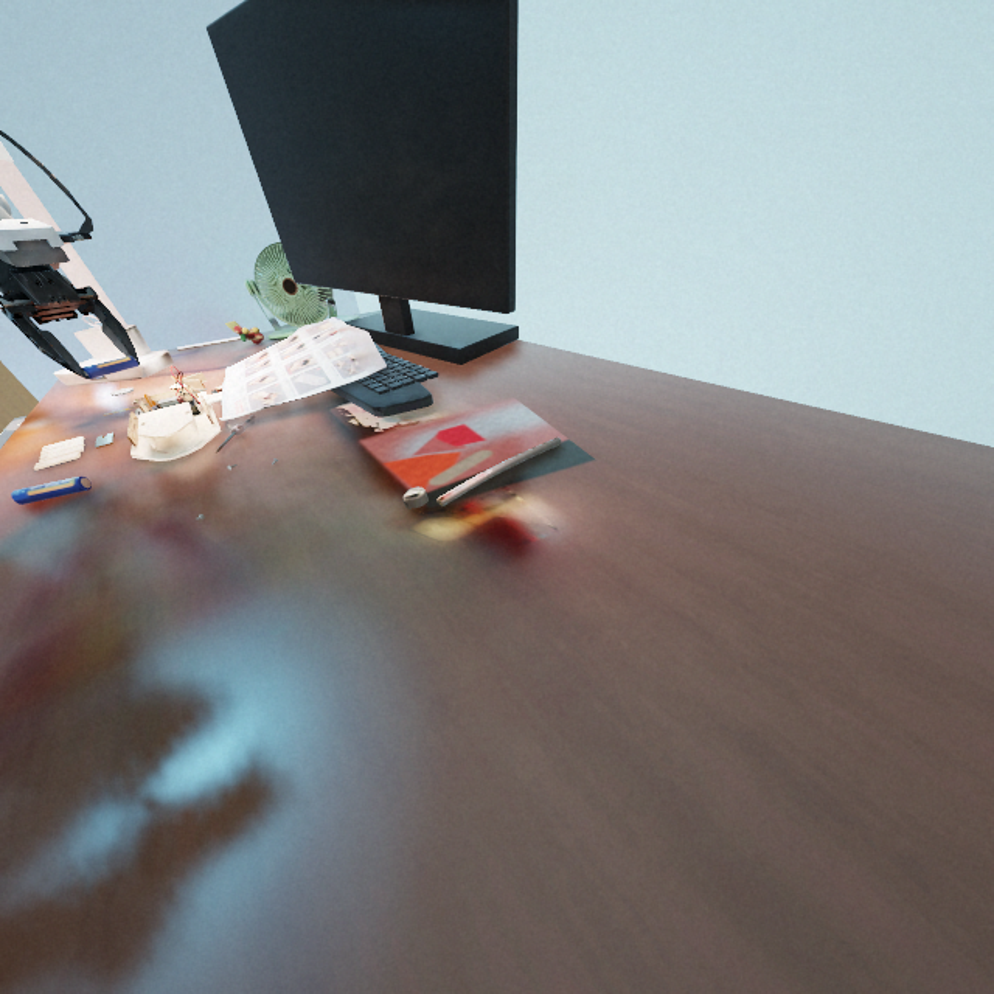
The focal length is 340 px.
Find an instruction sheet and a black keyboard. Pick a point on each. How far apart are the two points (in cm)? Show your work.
Instruction sheet: at (281, 367), depth ≈ 51.6 cm
Black keyboard: at (376, 389), depth ≈ 44.0 cm
Gap across the image ≈ 18.0 cm
Depth gap = 51.6 - 44.0 = 7.6 cm
Total distance = sqrt(gap across the image^2 + depth gap^2) = sqrt(18.0^2 + 7.6^2) = 19.5 cm
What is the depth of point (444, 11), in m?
0.310
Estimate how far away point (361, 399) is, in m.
0.425
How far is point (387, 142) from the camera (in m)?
0.408
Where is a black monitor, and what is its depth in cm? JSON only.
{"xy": [319, 87], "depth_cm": 42.3}
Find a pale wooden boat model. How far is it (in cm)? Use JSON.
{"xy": [170, 421], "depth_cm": 38.1}
